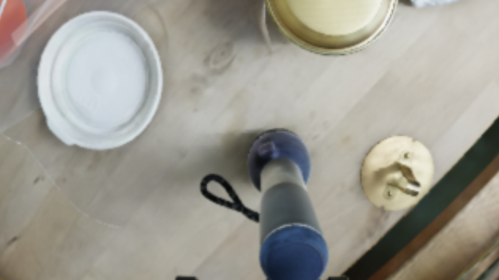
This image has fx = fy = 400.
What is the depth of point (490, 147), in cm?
38.8
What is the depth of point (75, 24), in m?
0.252
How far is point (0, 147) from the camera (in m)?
0.290
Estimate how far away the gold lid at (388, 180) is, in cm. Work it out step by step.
Actual size ≈ 5.9 cm
Endpoints: (369, 200), (424, 145)
Apparent size = √((424 − 369)² + (200 − 145)²) = 78 px
Distance from the camera = focal length × actual size ÷ apparent size = 400 × 5.9 ÷ 78 = 30.3 cm
